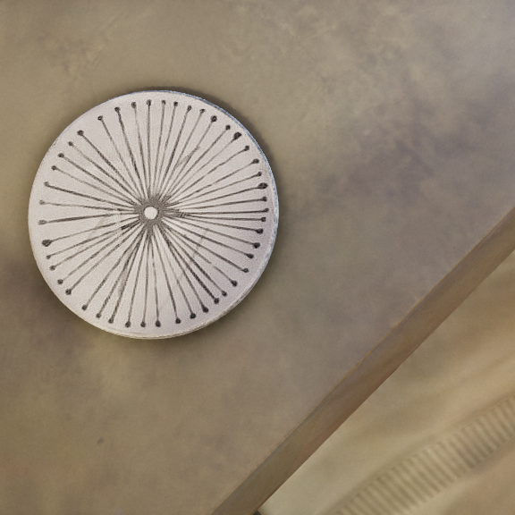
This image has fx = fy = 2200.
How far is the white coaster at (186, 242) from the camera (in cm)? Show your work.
Actual size ≈ 10.4 cm
Edge pixels: (64, 303), (243, 125)
Size in pixels = √((243 − 64)² + (303 − 125)²) = 252 px
Depth = focal length × actual size ÷ size in pixels = 2200 × 10.4 ÷ 252 = 90.8 cm
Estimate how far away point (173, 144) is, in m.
0.910
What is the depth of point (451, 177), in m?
0.910
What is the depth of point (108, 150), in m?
0.911
